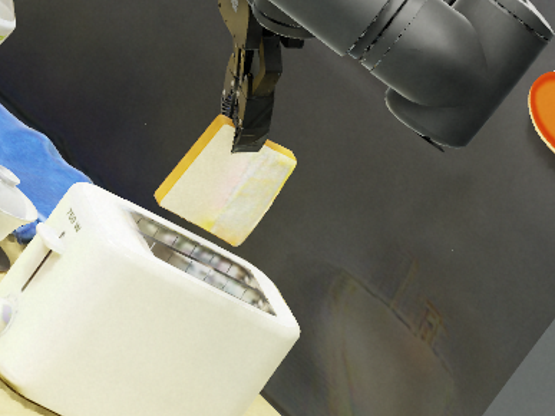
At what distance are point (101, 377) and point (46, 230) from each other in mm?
134

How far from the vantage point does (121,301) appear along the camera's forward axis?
162.96 inches

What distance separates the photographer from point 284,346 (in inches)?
166.03

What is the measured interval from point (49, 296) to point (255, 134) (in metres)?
0.222

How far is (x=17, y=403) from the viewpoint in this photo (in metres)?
4.160

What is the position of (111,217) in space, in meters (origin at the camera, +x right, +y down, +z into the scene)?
(-0.142, 0.008, 4.172)

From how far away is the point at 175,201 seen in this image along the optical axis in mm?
4177

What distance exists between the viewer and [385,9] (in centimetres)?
370.3

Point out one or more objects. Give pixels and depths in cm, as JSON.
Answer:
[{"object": "bread slice", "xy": [210, 172], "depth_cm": 417.2}, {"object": "white teacup lid", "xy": [2, 197], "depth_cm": 438.8}, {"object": "cream toaster", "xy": [187, 363], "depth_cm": 418.8}]

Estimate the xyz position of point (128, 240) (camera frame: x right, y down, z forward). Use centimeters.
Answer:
(-12.6, 2.7, 414.7)

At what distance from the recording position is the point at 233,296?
13.763 ft

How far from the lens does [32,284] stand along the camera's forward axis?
417.3cm

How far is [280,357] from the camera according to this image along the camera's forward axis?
13.864 ft
